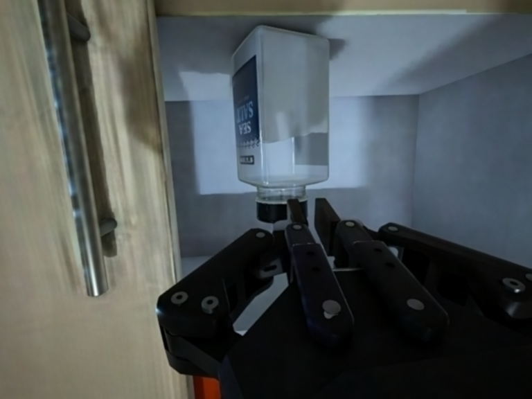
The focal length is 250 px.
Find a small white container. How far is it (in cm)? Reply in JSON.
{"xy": [285, 96], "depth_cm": 21.2}
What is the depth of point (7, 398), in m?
0.206
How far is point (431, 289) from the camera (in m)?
0.106
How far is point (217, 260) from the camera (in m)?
0.099
